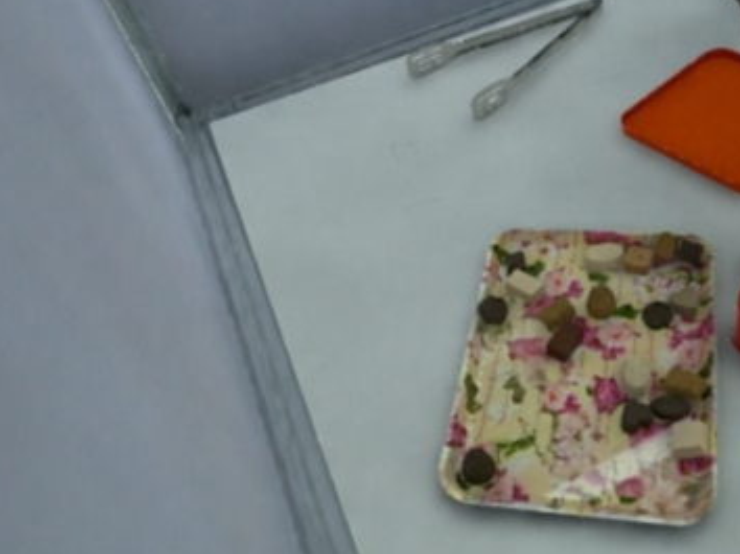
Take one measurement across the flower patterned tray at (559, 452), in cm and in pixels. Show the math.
Actual size: about 21.7 cm
Opposite edges: (460, 372), (716, 380)
Size in pixels = sqrt((716 - 460)^2 + (380 - 372)^2) = 256 px
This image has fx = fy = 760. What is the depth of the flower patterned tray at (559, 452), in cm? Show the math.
Distance = focal length * actual size / size in pixels = 760 * 21.7 / 256 = 64.4 cm
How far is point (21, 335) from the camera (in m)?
0.285
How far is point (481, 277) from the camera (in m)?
0.758
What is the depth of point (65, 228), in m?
0.392
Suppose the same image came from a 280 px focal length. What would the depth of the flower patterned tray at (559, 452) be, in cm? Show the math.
Distance = focal length * actual size / size in pixels = 280 * 21.7 / 256 = 23.7 cm
